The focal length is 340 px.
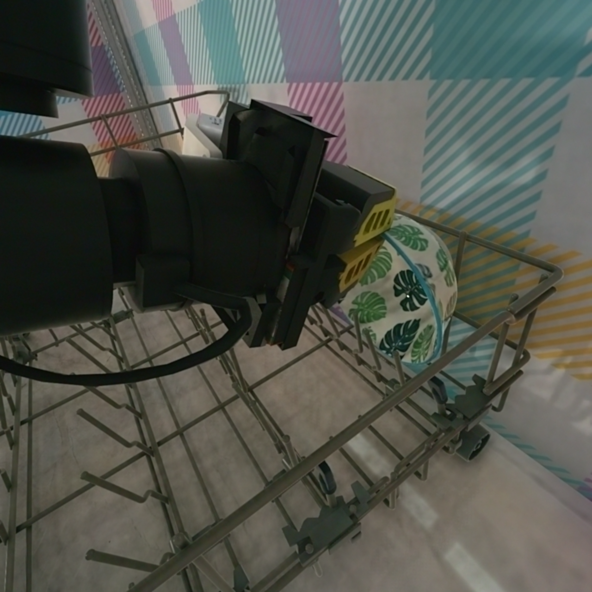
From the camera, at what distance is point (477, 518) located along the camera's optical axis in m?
0.24

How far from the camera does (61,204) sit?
0.284ft

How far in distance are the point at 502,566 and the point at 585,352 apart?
0.15 meters

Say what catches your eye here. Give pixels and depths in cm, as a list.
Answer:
- wire dish rack (334, 534): 17.4 cm

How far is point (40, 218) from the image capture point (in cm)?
8.4

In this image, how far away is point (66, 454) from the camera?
12.99 inches

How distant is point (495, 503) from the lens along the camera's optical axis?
0.811 feet

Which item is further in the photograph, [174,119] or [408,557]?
[174,119]

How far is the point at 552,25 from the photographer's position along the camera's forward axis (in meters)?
0.17

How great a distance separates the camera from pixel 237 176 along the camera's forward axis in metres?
0.12

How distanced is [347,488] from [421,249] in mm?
194

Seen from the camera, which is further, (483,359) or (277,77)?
(277,77)

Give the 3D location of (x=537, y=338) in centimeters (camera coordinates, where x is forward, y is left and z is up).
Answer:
(24.7, -17.4, -3.0)

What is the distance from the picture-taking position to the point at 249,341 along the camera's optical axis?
0.16 meters

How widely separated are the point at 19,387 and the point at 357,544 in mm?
354

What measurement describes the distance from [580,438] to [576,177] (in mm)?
187

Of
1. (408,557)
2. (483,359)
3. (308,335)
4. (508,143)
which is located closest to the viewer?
(508,143)

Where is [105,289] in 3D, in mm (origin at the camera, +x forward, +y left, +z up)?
(98, 55, 2)
